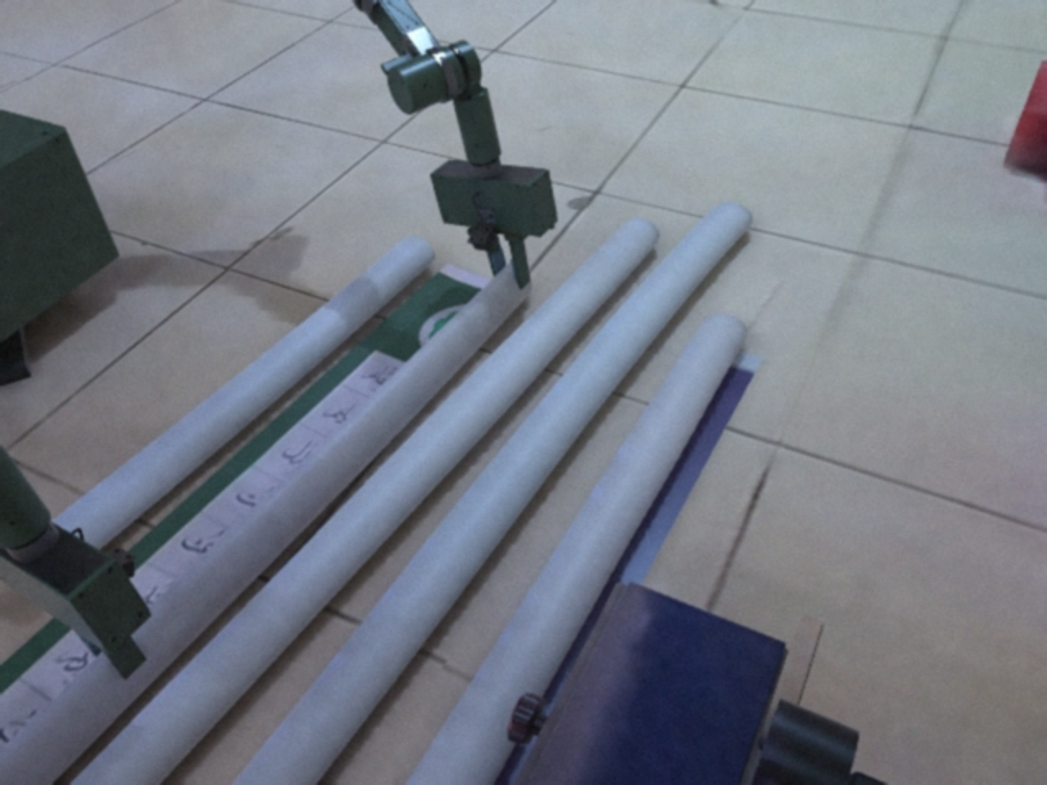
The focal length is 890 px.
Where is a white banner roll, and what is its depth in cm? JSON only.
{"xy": [151, 762], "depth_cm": 73.6}
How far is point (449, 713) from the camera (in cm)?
80.1
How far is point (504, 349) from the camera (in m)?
1.083
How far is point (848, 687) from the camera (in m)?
0.805
